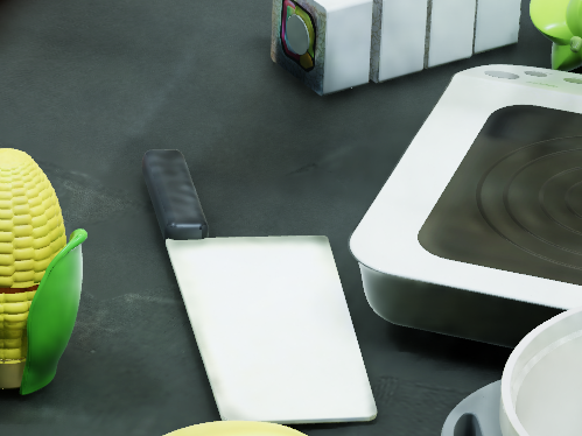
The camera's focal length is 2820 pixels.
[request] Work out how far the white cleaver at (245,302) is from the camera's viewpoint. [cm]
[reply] About 93.4 centimetres
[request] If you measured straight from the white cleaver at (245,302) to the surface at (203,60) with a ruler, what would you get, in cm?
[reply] About 18.7 centimetres
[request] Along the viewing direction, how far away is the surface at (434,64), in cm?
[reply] About 109.4 centimetres
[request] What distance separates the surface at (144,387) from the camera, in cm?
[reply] About 89.7 centimetres
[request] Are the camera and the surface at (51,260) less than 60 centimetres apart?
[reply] No
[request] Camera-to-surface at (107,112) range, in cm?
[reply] About 105.7 centimetres
